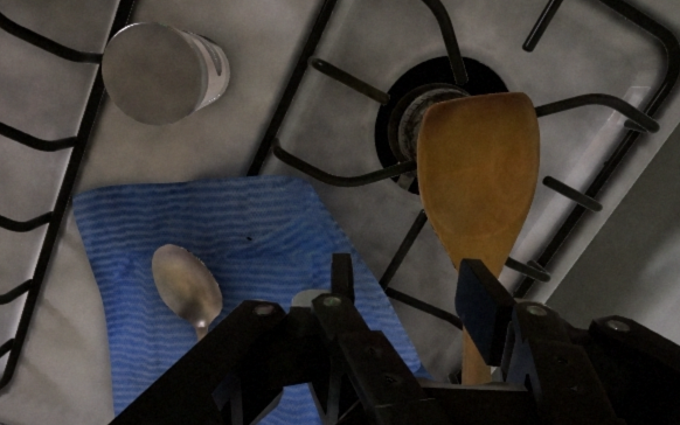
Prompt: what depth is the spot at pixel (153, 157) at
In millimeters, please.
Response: 281 mm

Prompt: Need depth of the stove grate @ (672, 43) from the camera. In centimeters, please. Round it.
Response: 29 cm

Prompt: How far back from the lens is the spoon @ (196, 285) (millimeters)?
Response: 275 mm

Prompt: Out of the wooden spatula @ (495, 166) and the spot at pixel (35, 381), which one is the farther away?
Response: the spot at pixel (35, 381)

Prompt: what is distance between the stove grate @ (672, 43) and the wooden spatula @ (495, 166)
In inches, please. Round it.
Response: 6 in

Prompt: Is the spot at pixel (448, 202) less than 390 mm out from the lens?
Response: yes

